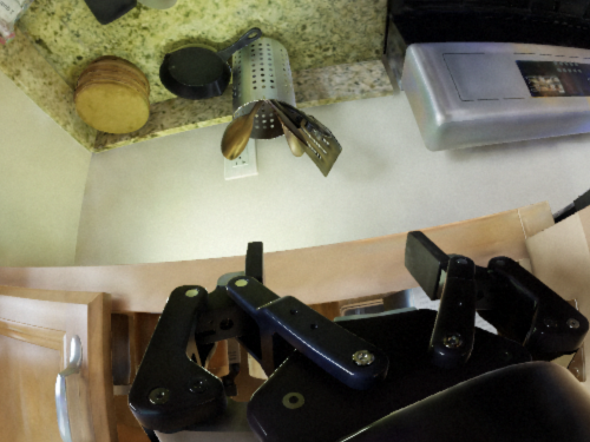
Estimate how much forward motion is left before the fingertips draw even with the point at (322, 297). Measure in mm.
24 mm
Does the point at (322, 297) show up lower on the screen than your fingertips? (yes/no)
Yes
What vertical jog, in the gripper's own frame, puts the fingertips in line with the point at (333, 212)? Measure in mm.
Down by 108 mm
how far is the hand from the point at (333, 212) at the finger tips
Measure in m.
0.39 m
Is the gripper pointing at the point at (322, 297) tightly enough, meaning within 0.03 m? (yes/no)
No
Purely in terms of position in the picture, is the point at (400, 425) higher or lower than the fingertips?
Lower
